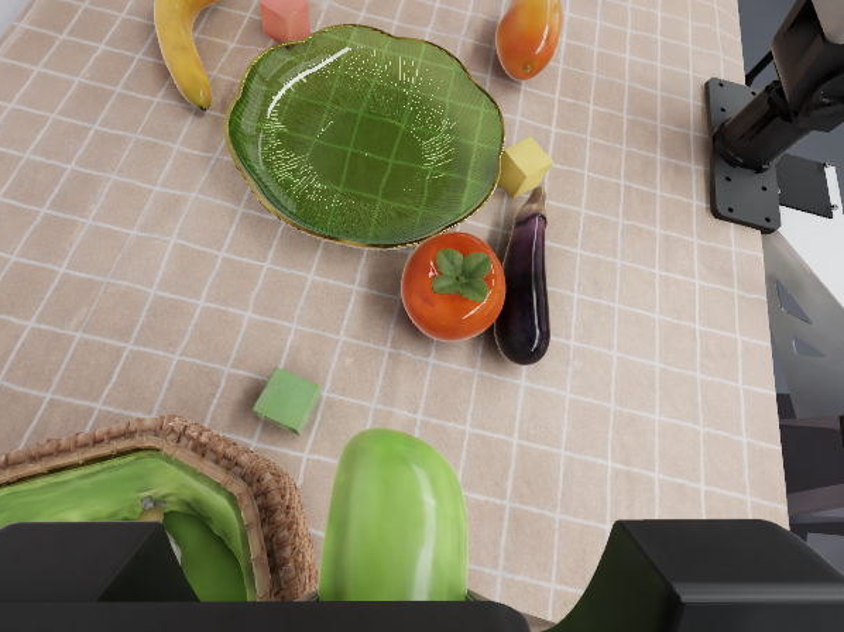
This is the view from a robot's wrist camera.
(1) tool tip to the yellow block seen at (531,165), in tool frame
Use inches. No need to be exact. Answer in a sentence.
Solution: Expressed in the hand's own frame, the displacement to the yellow block seen at (531,165) is 5 inches to the right, 6 inches up and 12 inches forward.
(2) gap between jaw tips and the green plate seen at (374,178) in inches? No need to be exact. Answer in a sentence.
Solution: The green plate seen at (374,178) lies roughly 14 inches from the fingertips.
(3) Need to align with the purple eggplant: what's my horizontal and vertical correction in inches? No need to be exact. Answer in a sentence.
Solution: In the plane at right angles to the fingers, the tool must move to align with the purple eggplant by 4 inches to the right and 3 inches up.
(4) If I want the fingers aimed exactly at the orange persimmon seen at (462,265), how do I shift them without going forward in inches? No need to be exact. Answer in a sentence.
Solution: Getting the TCP in line with the orange persimmon takes 2 inches to the right and 3 inches up.
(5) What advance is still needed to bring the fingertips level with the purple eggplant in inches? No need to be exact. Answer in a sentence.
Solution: The forward offset of the purple eggplant from the gripper's fingertips along the tool axis is 9 inches.
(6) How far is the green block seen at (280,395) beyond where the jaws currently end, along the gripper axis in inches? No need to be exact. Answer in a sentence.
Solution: Only counting the approach direction, the green block seen at (280,395) is forward of the fingertip plane by 6 inches.
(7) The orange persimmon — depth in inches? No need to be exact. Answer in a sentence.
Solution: Seen from the camera, the orange persimmon lies at a depth of 13 inches.
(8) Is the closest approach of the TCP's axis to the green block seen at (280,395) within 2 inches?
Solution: No.
